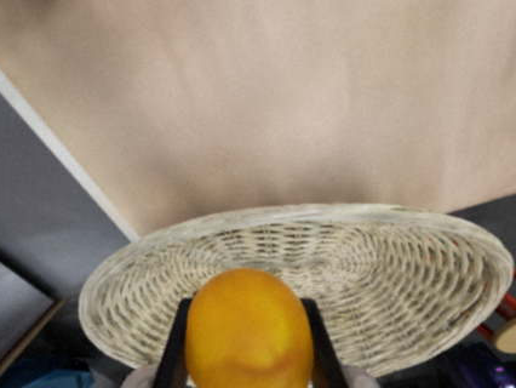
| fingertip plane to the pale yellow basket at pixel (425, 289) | 2.5 centimeters |
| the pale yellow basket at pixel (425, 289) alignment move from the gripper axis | right: 12.8 centimeters / down: 2.3 centimeters |
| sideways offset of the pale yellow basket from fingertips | right: 12.8 centimeters |
